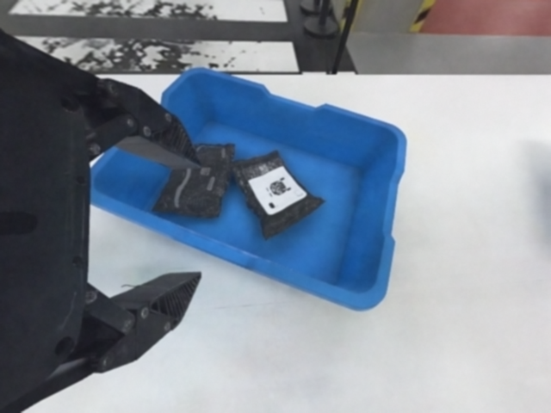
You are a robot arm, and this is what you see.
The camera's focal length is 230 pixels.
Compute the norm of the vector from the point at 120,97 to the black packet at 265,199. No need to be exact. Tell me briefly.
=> That's roughly 8 inches.
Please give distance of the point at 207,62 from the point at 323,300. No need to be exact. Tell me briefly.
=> Around 76 inches, point to point.
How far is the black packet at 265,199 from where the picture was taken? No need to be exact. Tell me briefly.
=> It's about 11 inches away.
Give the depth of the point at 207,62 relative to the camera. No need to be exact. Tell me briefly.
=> 67 inches from the camera.
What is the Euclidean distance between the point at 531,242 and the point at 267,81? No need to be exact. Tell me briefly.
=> Best guess: 20 inches.
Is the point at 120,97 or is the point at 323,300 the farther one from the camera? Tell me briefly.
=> The point at 323,300 sits farther back.
